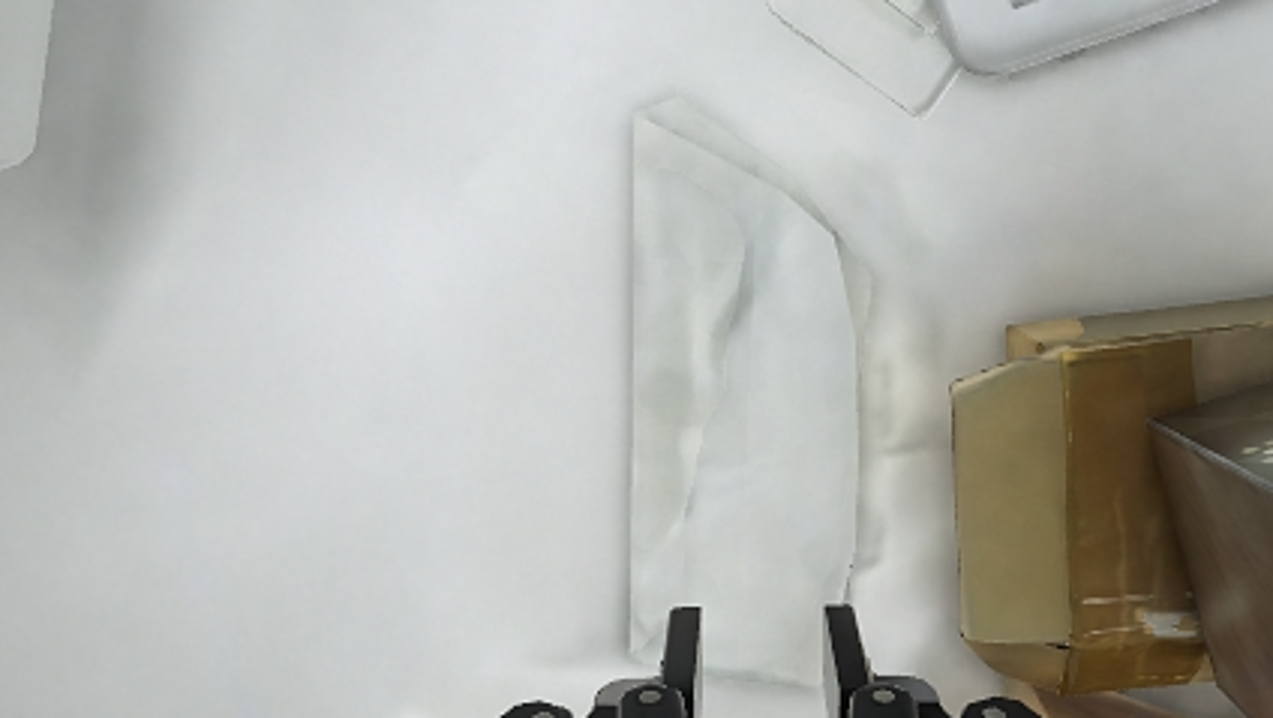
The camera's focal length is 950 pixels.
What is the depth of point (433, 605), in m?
0.41
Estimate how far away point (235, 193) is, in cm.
36.8
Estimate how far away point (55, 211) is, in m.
0.37
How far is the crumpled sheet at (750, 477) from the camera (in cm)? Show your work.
Actual size ≈ 22.1 cm
Opposite edges: (749, 681), (754, 147)
Apparent size = √((754 − 749)² + (681 − 147)²) = 534 px
Distance = focal length × actual size ÷ apparent size = 950 × 22.1 ÷ 534 = 39.3 cm
